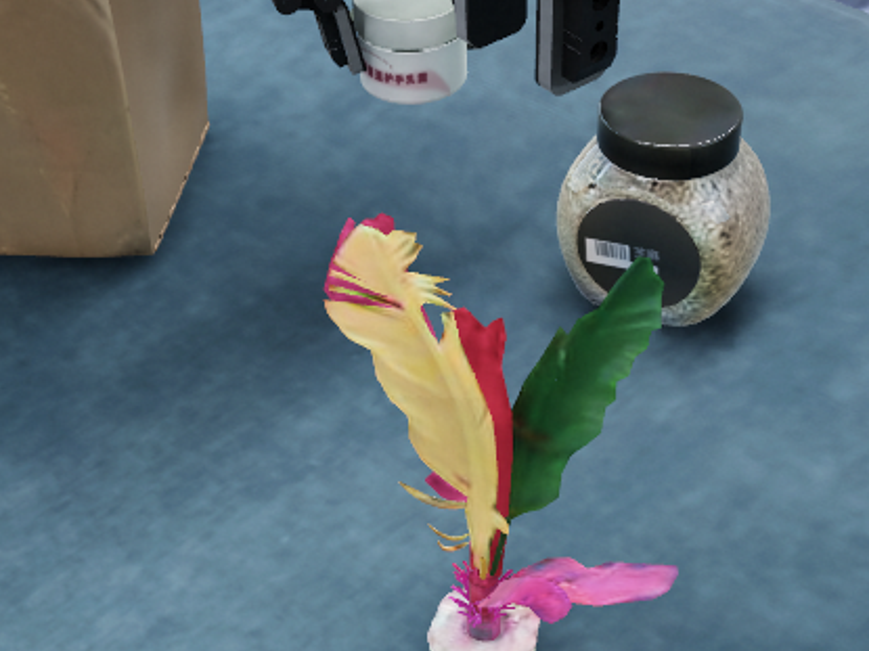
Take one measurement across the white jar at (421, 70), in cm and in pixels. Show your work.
True size ≈ 4.8 cm
Edges: (366, 70), (466, 70)
Apparent size = 466 - 366 = 100 px
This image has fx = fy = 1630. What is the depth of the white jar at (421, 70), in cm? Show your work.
Depth = focal length × true size / apparent size = 1630 × 4.8 / 100 = 78.2 cm
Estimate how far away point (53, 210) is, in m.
0.807
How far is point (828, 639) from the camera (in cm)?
61.9
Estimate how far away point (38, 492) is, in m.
0.693
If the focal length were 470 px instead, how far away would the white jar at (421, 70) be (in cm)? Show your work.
Depth = focal length × true size / apparent size = 470 × 4.8 / 100 = 22.6 cm
